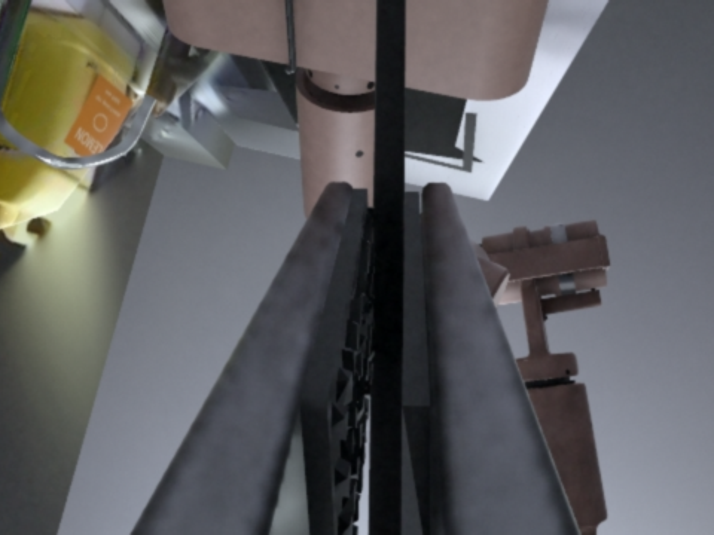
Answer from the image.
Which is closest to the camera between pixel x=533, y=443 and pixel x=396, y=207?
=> pixel x=533, y=443
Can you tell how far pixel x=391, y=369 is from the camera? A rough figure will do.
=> 9cm
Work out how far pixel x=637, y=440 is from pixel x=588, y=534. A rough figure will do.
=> 82cm
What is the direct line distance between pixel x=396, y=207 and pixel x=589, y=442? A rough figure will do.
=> 52cm
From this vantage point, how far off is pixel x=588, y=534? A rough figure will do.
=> 53cm
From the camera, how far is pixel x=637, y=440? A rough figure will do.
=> 125cm
